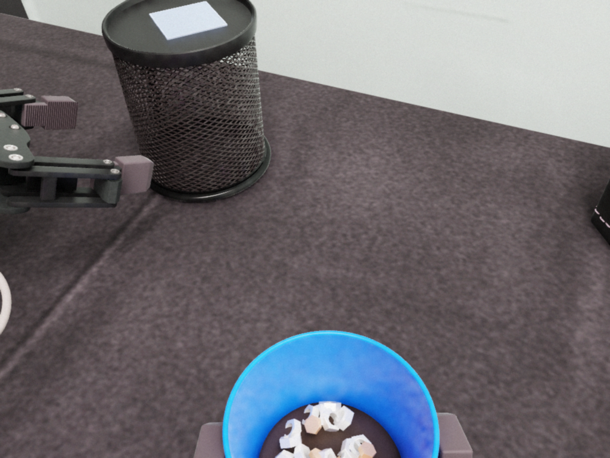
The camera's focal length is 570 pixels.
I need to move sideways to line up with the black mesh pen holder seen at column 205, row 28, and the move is 56 millimeters to the left.
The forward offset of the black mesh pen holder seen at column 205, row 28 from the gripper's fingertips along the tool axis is 189 millimeters.
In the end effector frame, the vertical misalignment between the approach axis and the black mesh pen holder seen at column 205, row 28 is 116 millimeters up.
